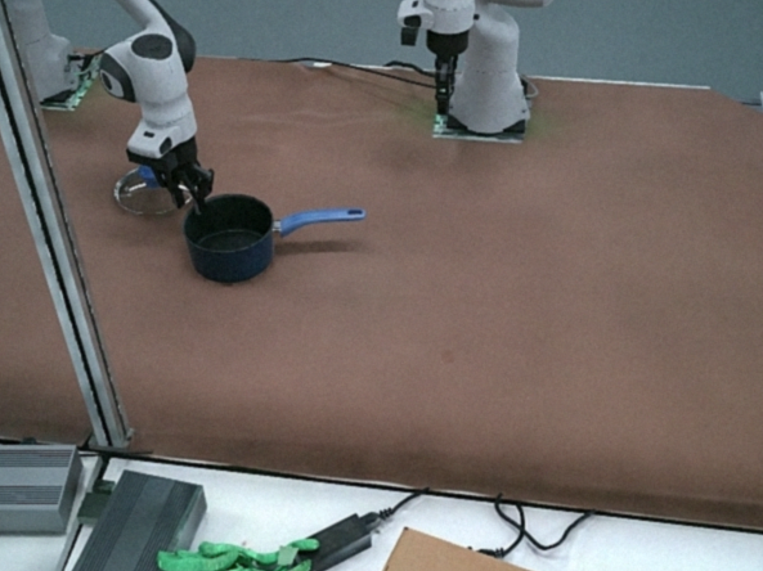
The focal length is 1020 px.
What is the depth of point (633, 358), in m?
1.75
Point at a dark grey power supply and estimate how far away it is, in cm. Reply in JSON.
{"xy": [125, 529], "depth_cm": 145.7}
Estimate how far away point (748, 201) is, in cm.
204.8
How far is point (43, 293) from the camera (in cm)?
190.8
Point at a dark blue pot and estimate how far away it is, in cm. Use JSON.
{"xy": [221, 230], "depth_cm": 201.6}
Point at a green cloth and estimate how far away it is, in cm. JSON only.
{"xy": [218, 558], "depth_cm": 139.5}
